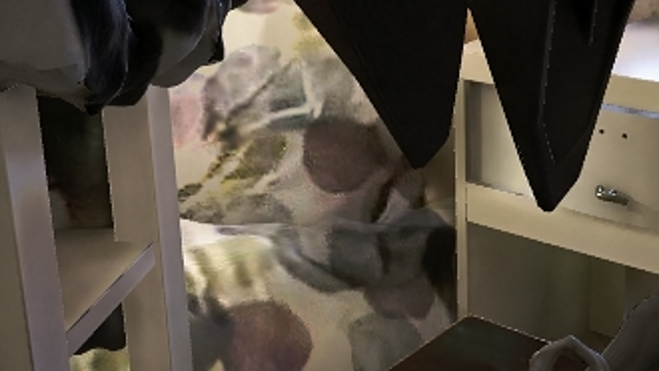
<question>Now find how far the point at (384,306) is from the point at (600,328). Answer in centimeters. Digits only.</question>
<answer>51</answer>
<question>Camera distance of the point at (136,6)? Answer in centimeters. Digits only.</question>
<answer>47</answer>
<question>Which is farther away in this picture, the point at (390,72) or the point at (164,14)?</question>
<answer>point at (164,14)</answer>
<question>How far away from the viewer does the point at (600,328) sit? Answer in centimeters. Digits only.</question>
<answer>183</answer>
